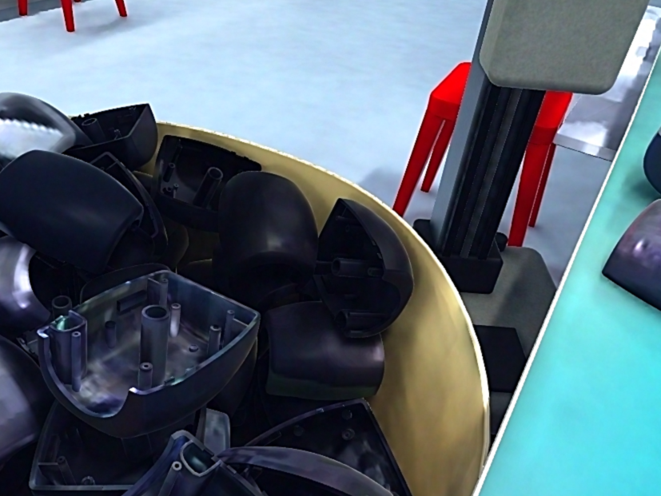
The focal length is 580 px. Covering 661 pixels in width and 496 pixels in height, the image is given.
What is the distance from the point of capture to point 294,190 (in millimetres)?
641

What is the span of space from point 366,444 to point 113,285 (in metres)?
0.280

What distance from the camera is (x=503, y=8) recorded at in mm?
741

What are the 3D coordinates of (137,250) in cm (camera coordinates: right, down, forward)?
(-20.9, 0.3, 62.2)

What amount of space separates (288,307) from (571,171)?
1712 millimetres

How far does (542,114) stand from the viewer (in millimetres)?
1334

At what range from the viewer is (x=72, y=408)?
35.1 centimetres

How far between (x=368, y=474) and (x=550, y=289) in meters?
0.838

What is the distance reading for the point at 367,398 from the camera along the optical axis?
679 millimetres

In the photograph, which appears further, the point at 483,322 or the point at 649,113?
the point at 483,322

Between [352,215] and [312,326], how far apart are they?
4.84 inches

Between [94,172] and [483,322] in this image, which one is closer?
[94,172]

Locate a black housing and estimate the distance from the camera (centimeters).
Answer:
(147, 339), 37.8 centimeters

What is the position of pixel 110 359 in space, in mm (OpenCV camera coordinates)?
(-156, 79, 406)

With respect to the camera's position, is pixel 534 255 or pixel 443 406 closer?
pixel 443 406

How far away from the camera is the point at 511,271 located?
1223mm

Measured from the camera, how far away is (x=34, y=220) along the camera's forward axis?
0.510m

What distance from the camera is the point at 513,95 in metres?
0.905
